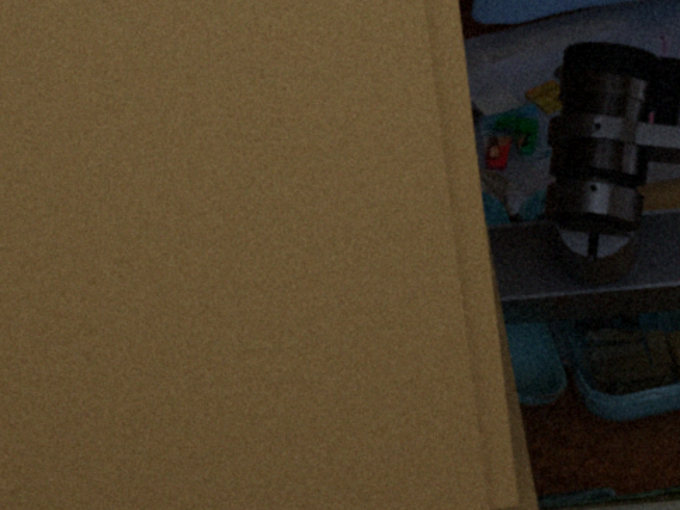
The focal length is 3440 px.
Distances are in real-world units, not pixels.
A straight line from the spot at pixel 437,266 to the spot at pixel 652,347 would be 0.887 m long.
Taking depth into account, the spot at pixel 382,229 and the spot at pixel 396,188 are 0.018 m apart.
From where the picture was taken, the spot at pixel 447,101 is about 1.181 m away.
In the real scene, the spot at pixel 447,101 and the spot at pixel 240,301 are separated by 0.101 m, point to point.
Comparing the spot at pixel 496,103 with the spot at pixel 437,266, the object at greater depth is the spot at pixel 496,103.
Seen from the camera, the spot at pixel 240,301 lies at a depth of 1.200 m.
